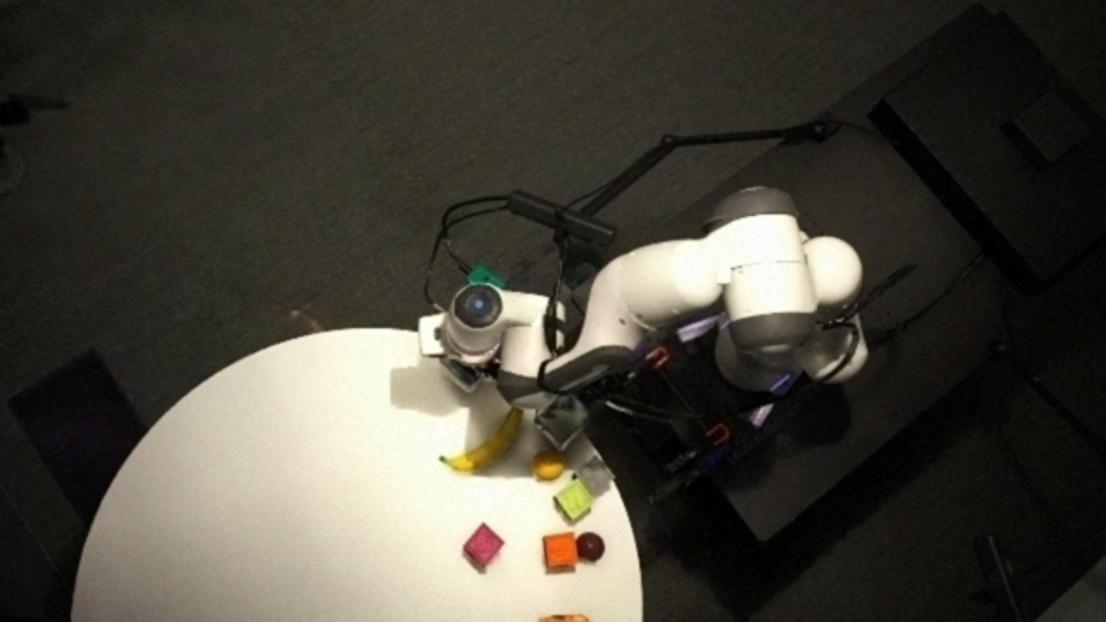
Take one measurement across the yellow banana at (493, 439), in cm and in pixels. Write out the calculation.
Actual size ≈ 15.1 cm
Opposite edges: (453, 468), (521, 421)
Apparent size = sqrt((521 - 453)^2 + (468 - 421)^2) = 83 px
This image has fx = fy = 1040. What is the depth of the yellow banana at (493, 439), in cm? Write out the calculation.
Distance from the camera = focal length * actual size / apparent size = 1040 * 15.1 / 83 = 189.2 cm
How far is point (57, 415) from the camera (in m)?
2.609
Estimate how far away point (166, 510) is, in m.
1.856
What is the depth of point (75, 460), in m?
2.580
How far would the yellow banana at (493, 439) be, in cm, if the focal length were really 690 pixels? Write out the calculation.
Distance from the camera = focal length * actual size / apparent size = 690 * 15.1 / 83 = 125.5 cm
